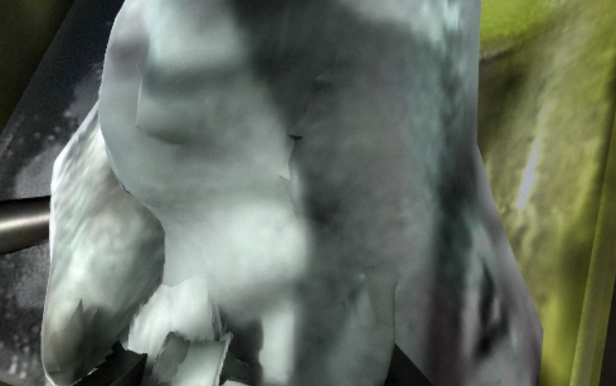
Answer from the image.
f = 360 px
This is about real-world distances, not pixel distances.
Input: Say how far the point at column 580, row 347 is from the point at column 357, row 88. A rough figure will do. Don't use digits.
Output: Twelve centimetres.
Input: Say how far the point at column 110, row 256 is from the point at column 578, row 342. A rough figure will do. Don't use digits.
Output: Fifteen centimetres.
Input: Say how far the point at column 134, row 300 is from the point at column 527, row 355. A rough figure will do. Don't use digits.
Output: Ten centimetres.
Input: which is nearer, the point at column 508, row 99 or the point at column 110, row 256
Output: The point at column 110, row 256.
Input: Is it the point at column 357, row 88 or the point at column 578, row 342 that's closer to the camera?
Output: The point at column 357, row 88.
Input: distance camera the point at column 527, row 355
A rough figure will do. Don't use digits.
Output: Ten centimetres.
Input: Quick one: the point at column 134, row 300 nearer the lens than the point at column 580, row 347? (Y/N)
Output: Y.
